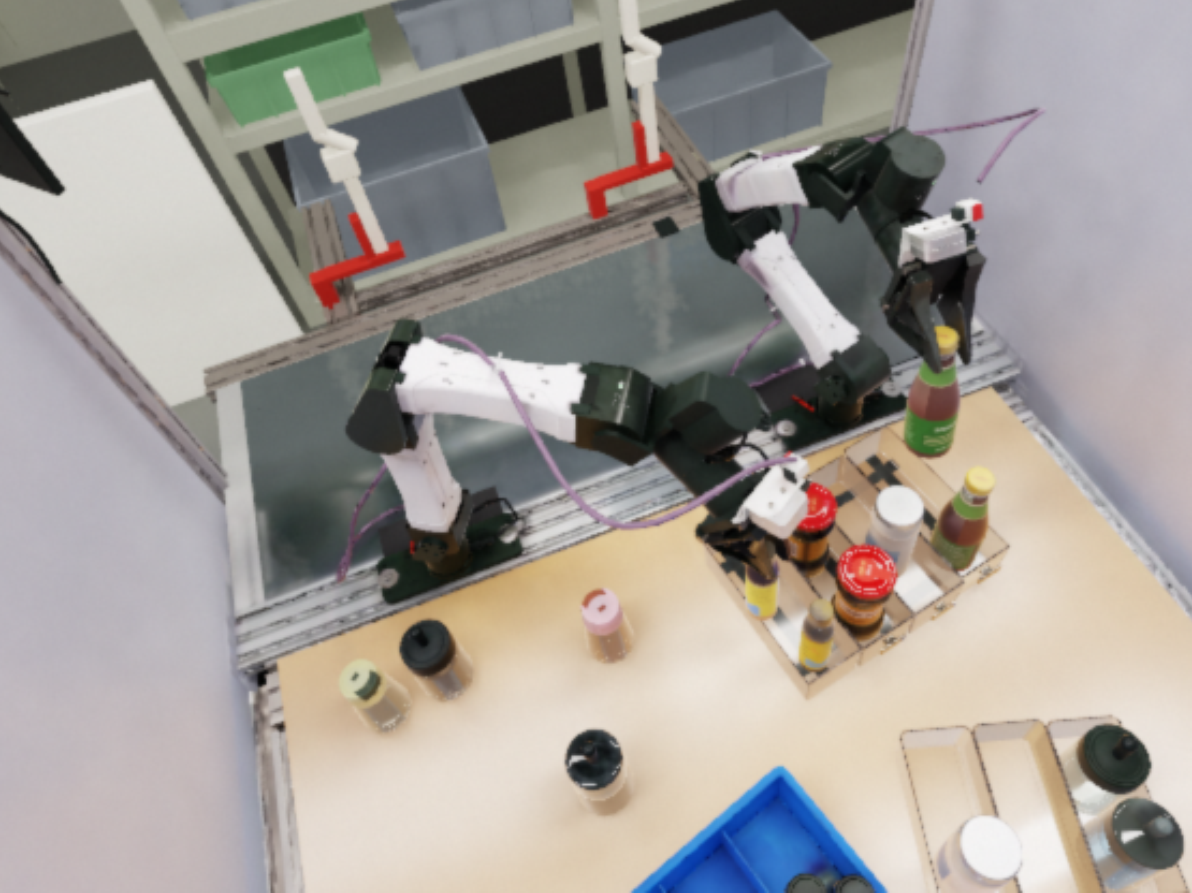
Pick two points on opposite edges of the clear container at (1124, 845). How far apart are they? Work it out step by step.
Actual span ≈ 9.0 cm
Edge pixels: (1095, 861), (1176, 820)
Span in pixels = √((1176 - 1095)² + (861 - 820)²) = 91 px
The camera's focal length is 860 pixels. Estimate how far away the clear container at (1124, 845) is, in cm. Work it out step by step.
Depth = focal length × actual span / span in pixels = 860 × 9.0 / 91 = 85.1 cm
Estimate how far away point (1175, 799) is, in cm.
93.7
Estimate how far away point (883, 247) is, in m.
0.945
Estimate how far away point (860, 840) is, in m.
0.946
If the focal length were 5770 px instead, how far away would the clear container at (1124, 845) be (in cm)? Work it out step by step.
Depth = focal length × actual span / span in pixels = 5770 × 9.0 / 91 = 570.7 cm
